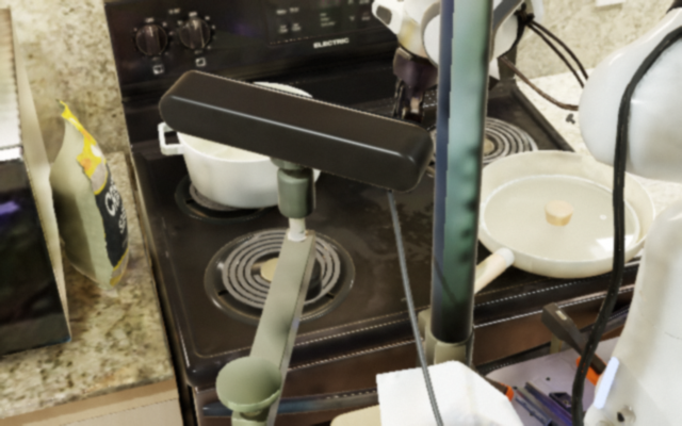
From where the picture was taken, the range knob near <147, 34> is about 1.61 metres away.
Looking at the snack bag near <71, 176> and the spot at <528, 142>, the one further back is the spot at <528, 142>.
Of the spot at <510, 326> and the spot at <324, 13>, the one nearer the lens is the spot at <510, 326>.
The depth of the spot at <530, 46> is 2.02 metres.
